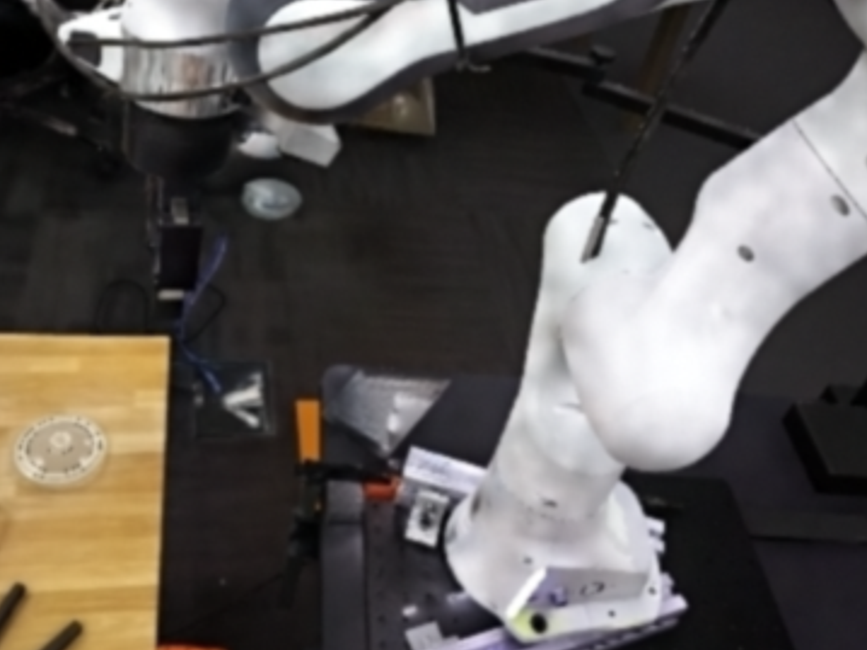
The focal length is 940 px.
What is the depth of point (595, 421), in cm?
67.2
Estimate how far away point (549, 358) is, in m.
0.790
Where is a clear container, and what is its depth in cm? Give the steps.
Location: (66, 453)
Edge pixels: (14, 450), (103, 450)
Size in the image = 103 - 14 = 89 px
True size ≈ 9.2 cm
Depth = focal length · true size / size in the image = 940 · 9.2 / 89 = 97.2 cm
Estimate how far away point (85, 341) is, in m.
1.164
